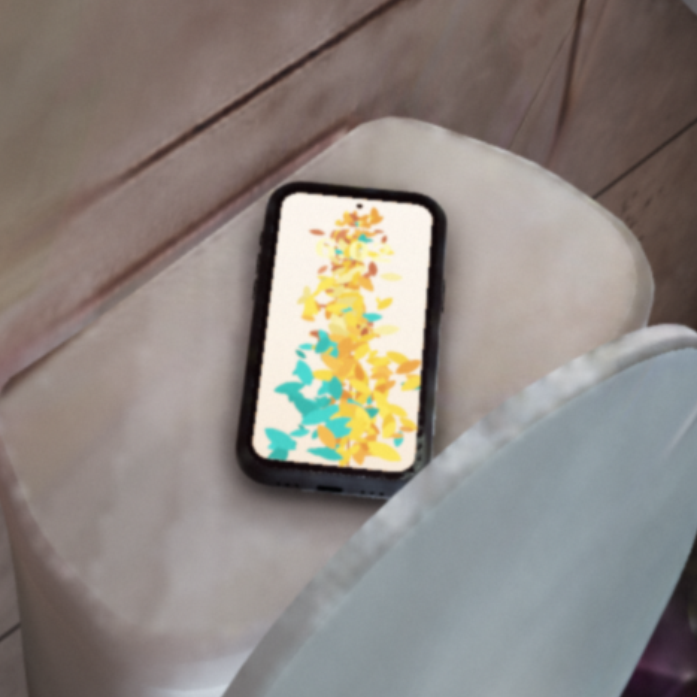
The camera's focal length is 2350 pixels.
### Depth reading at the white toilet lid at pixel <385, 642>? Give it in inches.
approx. 38.6 inches

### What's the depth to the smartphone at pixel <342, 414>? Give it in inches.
approx. 39.8 inches

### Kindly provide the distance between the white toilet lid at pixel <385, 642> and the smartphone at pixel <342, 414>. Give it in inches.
approx. 4.0 inches

